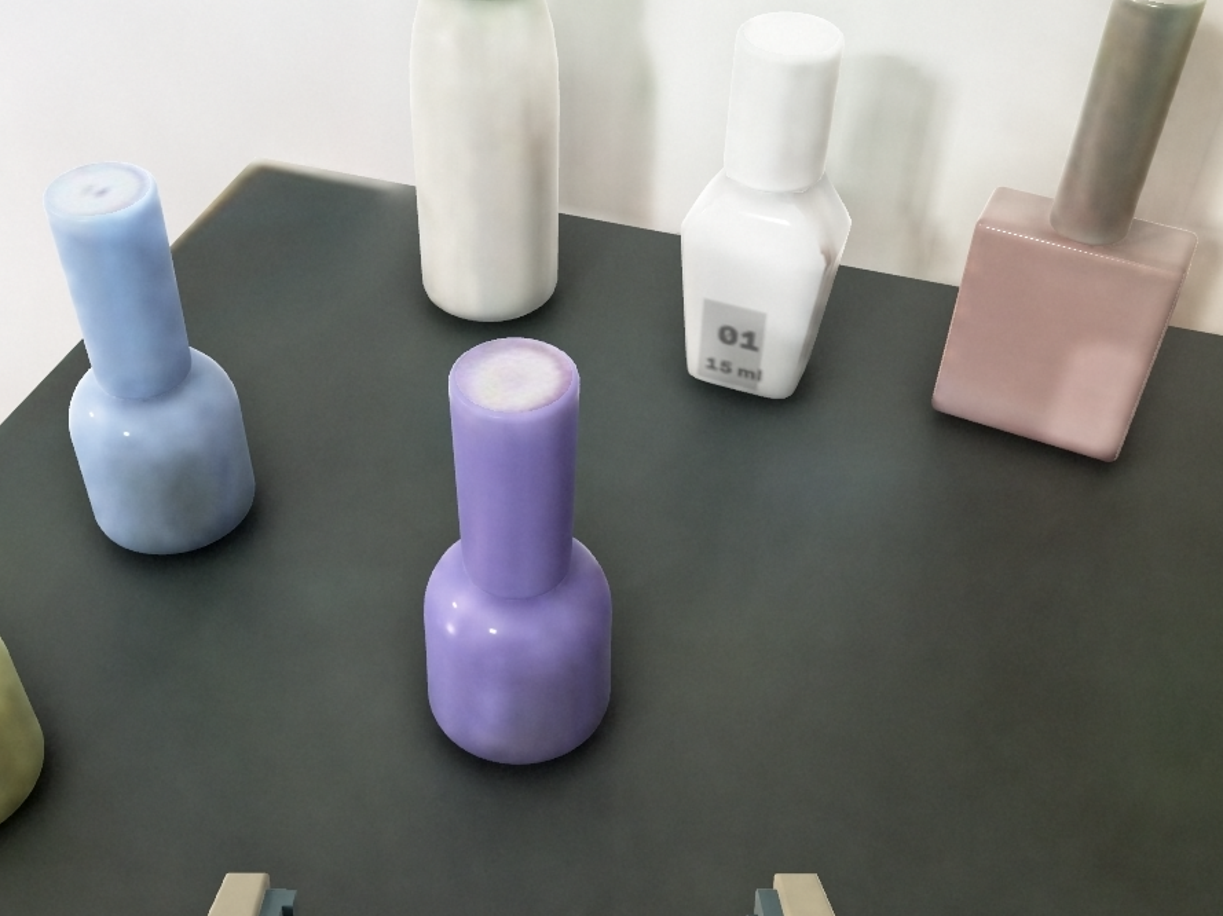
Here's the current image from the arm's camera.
width of the pink square bottle at (1075, 387) in scene (millimetres) ... 37
line length the white bottle at (494, 227) to the pink square bottle at (1075, 387) (millimetres) ... 119
the light blue bottle at (156, 457) depth (millimetres) ... 242
